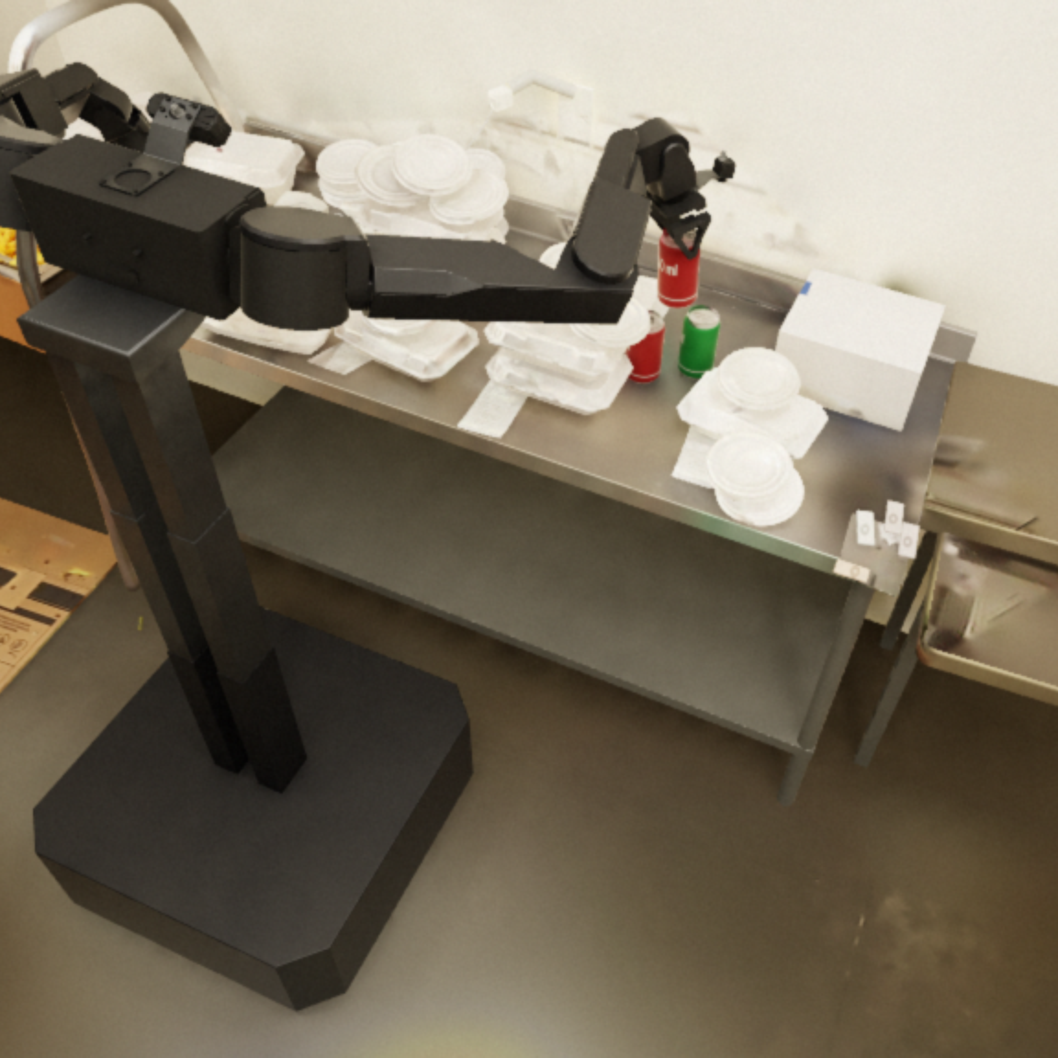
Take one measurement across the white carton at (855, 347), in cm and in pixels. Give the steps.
Actual size: about 24.9 cm
Endpoints: (782, 325), (923, 368)
Size in the image = sqrt((923 - 782)^2 + (368 - 325)^2) = 147 px
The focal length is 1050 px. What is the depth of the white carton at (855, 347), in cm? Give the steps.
Depth = focal length * actual size / size in the image = 1050 * 24.9 / 147 = 177.9 cm
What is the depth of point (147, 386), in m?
1.220
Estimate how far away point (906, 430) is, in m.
1.842
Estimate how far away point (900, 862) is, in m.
2.164
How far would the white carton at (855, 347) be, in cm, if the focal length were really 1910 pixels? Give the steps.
Depth = focal length * actual size / size in the image = 1910 * 24.9 / 147 = 323.5 cm
